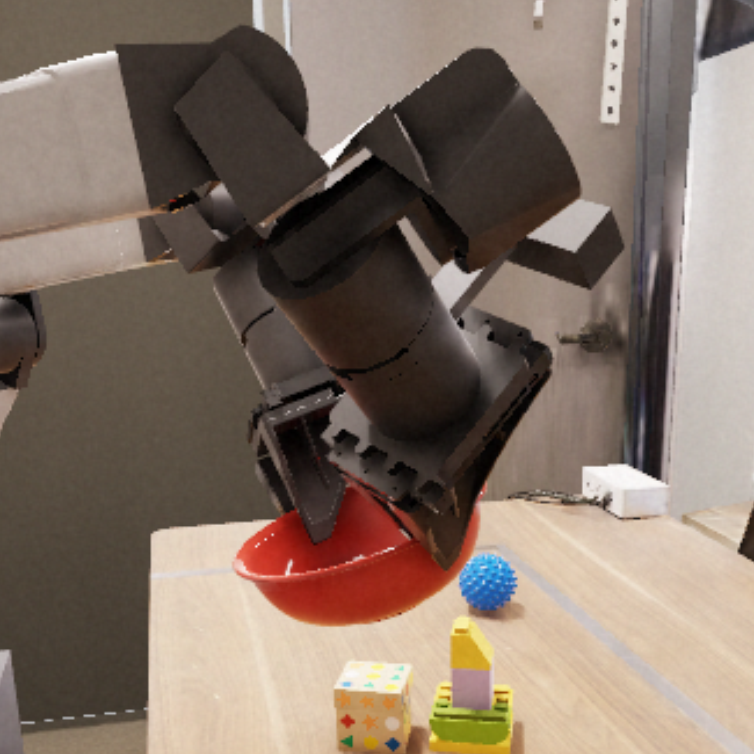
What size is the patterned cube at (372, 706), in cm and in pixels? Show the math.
True span ~ 7.3 cm
Endpoints: (370, 751), (374, 663)
Apparent span = sqrt((374 - 370)**2 + (751 - 663)**2) = 88 px
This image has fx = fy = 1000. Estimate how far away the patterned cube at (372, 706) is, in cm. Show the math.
Distance from the camera = focal length * true span / apparent span = 1000 * 7.3 / 88 = 83.0 cm
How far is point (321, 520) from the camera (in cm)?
62.8
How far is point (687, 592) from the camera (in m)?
1.139
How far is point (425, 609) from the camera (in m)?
1.129
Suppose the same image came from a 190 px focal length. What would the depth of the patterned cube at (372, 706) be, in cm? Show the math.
Distance from the camera = focal length * true span / apparent span = 190 * 7.3 / 88 = 15.8 cm
